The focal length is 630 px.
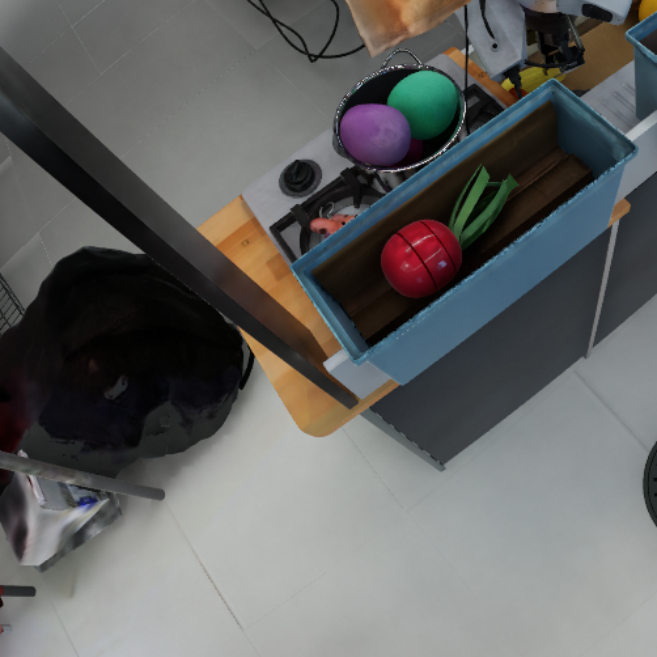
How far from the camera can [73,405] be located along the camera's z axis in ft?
3.446

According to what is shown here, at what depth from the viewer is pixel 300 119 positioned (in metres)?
1.489

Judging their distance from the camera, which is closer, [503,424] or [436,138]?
[436,138]

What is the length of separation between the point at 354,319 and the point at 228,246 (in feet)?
0.854

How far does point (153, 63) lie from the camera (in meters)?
1.757

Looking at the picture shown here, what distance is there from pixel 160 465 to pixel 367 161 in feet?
3.105

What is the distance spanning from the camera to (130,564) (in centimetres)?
124.8

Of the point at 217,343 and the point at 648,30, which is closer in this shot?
the point at 648,30

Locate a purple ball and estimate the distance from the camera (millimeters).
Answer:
(364, 123), 540 millimeters

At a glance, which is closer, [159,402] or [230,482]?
[159,402]

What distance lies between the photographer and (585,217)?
1.538 feet

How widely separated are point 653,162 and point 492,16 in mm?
216

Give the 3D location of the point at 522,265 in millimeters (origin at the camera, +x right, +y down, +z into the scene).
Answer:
(149, -48, 470)

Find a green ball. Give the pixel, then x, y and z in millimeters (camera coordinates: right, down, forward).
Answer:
(412,97), at (76, -212, 552)

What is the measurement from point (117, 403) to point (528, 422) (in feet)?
2.389

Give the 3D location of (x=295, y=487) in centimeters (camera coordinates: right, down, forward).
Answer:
(-6.6, 30.5, 119.3)

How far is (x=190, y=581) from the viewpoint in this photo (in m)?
1.195

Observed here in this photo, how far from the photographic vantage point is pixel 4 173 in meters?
1.827

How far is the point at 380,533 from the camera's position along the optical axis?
1.113 meters
